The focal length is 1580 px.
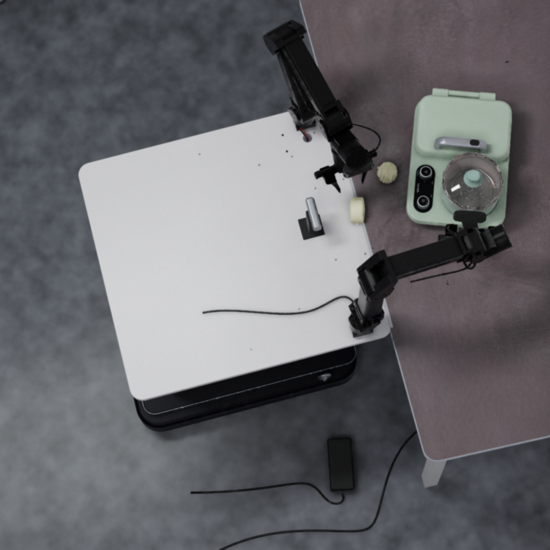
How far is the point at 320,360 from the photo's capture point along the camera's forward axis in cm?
476.8

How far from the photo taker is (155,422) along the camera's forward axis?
4.751 meters

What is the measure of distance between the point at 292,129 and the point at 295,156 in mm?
79

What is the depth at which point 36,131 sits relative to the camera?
5.167 meters

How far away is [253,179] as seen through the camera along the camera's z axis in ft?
14.054

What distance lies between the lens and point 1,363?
4.946 metres

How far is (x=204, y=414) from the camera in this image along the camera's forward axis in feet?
15.605

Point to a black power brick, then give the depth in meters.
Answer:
(338, 476), 4.770 meters

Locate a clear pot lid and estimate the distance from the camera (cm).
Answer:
(465, 180), 408.3 cm

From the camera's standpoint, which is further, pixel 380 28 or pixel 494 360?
pixel 380 28

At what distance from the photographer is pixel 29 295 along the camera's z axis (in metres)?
5.007

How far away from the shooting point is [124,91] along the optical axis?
519.8 centimetres

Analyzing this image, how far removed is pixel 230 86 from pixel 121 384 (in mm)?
1053

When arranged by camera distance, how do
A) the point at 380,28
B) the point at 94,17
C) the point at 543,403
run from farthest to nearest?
1. the point at 94,17
2. the point at 380,28
3. the point at 543,403

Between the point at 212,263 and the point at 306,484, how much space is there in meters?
0.920

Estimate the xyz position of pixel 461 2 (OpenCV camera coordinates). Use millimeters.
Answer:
(523, -763, 4412)

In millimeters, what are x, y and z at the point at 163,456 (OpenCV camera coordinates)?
(-343, 557, 4843)

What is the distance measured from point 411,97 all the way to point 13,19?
5.301ft

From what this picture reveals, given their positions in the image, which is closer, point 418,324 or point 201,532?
point 418,324

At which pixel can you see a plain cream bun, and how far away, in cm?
(355,210), 420.5 cm
